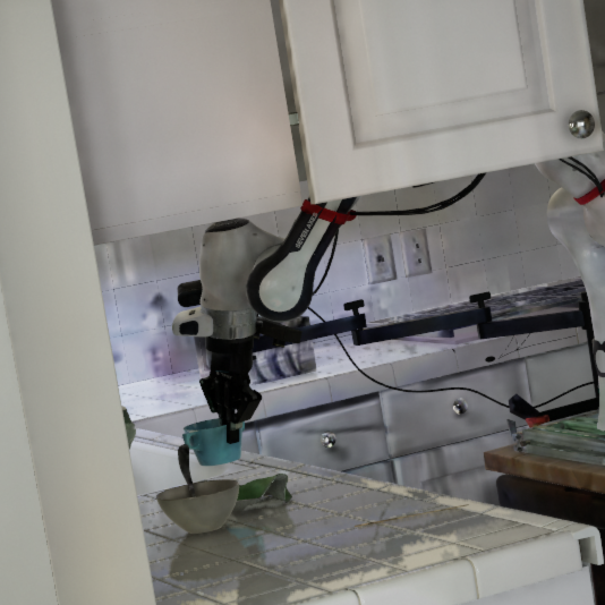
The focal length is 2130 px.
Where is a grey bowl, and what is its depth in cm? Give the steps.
Position in the image: (211, 517)
Opposite edges: (165, 513), (236, 501)
Apparent size = sqrt((236 - 165)^2 + (513 - 501)^2) = 72 px
Real size: about 10.6 cm
Depth = focal length * real size / apparent size = 2130 * 10.6 / 72 = 313.6 cm
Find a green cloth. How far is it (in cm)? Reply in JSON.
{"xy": [281, 492], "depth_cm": 326.4}
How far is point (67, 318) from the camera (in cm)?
241.8
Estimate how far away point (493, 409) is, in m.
4.736
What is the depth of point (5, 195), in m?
2.381
